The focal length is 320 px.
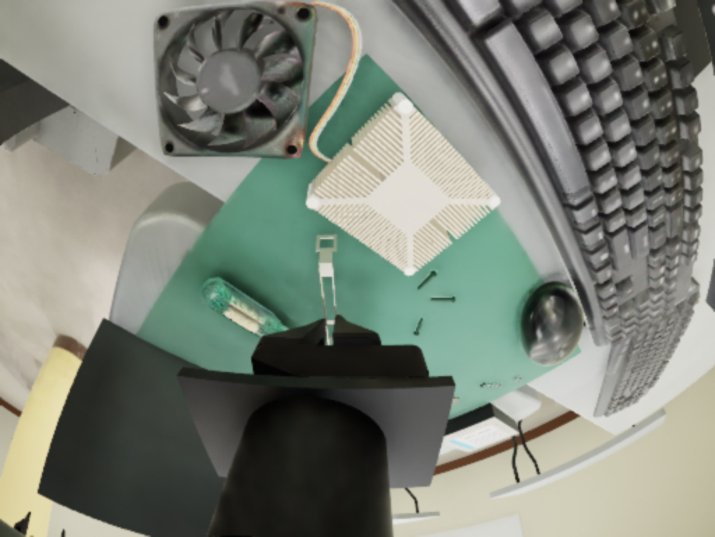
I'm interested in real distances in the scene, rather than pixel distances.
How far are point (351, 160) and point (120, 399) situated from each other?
10.60 inches

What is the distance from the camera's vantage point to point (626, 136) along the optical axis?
0.126m

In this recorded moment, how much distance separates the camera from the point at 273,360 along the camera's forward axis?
122mm

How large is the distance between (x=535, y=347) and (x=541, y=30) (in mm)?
256

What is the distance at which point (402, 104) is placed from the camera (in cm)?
12.3

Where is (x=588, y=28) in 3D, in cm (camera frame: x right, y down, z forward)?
(10.3, -10.6, 8.8)

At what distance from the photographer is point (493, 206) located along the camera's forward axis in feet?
0.522

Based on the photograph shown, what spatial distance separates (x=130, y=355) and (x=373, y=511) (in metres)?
0.276

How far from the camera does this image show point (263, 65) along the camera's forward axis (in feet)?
0.404

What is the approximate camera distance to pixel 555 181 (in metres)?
0.157

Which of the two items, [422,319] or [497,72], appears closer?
[497,72]

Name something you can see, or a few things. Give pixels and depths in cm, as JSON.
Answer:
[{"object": "black computer mouse", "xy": [539, 333], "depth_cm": 24.6}, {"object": "mounting clip", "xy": [327, 263], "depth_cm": 17.2}, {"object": "small black fan", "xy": [246, 97], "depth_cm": 12.3}, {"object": "finned heatsink", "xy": [384, 200], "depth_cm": 15.5}, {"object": "long green-handled screwdriver", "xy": [264, 320], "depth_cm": 22.3}, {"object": "black keyboard", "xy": [615, 234], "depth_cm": 17.1}]

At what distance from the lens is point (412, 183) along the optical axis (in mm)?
149

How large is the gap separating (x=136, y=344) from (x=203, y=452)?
4.70 inches

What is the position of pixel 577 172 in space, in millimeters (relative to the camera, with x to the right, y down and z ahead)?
(120, -52, 142)

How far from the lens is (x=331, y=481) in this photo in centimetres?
7.3

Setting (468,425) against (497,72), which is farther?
(468,425)
